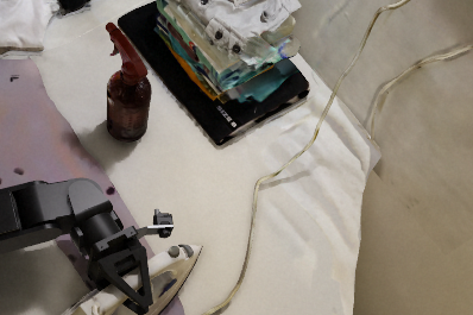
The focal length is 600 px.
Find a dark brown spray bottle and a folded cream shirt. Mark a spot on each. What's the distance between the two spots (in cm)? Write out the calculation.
Dark brown spray bottle: at (125, 98), depth ~ 93.1 cm
Folded cream shirt: at (184, 21), depth ~ 101.1 cm
Difference in the image plane ~ 16.6 cm
Depth difference = 101.1 - 93.1 = 8.0 cm
Distance = sqrt(difference in the image plane**2 + depth difference**2) = sqrt(16.6**2 + 8.0**2) = 18.4 cm
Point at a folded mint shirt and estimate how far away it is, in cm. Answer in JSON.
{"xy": [283, 46], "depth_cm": 103.3}
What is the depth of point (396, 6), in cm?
86.4
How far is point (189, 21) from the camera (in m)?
1.001
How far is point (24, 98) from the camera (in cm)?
103.2
